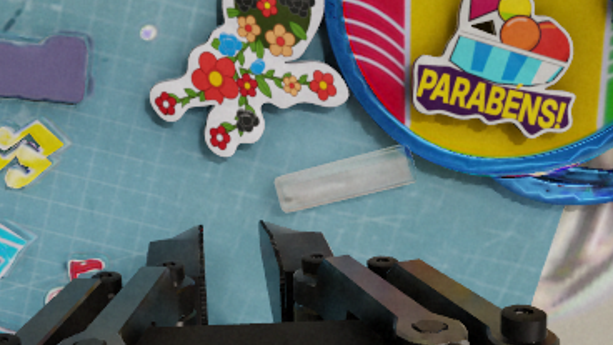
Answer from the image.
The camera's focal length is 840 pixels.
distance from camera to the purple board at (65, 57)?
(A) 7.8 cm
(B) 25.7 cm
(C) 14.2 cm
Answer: B
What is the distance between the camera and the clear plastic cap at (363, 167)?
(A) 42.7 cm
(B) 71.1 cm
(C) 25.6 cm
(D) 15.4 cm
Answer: C
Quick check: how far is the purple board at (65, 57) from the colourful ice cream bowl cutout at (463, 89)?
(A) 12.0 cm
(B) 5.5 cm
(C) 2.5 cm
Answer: A
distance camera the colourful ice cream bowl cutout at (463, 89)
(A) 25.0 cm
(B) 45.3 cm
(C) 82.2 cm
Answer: A
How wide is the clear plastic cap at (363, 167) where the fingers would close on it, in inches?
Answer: 0.5 in.
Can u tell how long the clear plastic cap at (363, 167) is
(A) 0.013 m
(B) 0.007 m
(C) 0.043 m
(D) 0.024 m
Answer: C
